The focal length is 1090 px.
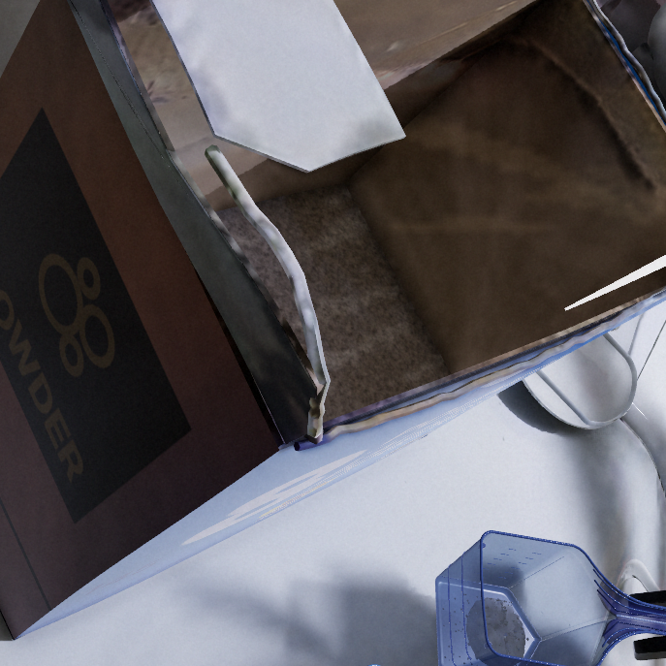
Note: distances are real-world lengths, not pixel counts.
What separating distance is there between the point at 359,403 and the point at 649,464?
0.975ft

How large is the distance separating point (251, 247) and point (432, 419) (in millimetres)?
177

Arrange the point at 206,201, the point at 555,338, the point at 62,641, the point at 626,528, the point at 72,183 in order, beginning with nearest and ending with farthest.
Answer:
the point at 206,201
the point at 72,183
the point at 555,338
the point at 62,641
the point at 626,528

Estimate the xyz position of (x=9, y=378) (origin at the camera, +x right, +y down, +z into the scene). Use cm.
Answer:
(-12.6, 1.8, 42.3)

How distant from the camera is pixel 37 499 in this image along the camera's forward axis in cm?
43.1

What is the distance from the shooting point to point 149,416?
0.354 meters

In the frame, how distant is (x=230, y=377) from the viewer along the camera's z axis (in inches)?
12.53

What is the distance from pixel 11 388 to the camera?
0.423 metres

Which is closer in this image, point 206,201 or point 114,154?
point 206,201

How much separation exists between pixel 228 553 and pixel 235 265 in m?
0.298

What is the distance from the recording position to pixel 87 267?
0.361 meters

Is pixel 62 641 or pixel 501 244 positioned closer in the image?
pixel 62 641

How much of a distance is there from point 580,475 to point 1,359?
1.421 ft

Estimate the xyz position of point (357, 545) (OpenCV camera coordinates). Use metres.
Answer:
(0.014, 0.119, 0.605)

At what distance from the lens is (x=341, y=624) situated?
0.577m

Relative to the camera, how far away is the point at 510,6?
1.688 feet

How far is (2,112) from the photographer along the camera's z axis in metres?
0.377

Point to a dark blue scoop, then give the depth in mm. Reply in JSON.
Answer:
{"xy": [528, 630], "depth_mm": 609}
